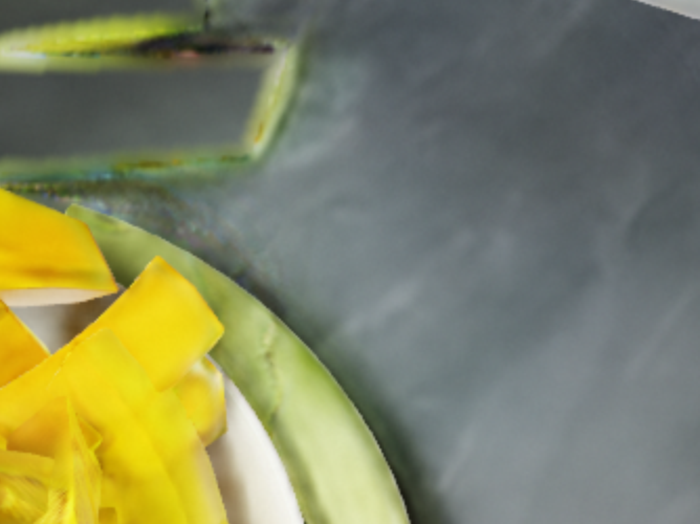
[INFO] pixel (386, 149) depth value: 27.6 inches
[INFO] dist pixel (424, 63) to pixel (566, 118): 1.5 inches
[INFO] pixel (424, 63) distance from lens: 28.0 inches
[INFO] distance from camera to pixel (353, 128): 27.7 inches
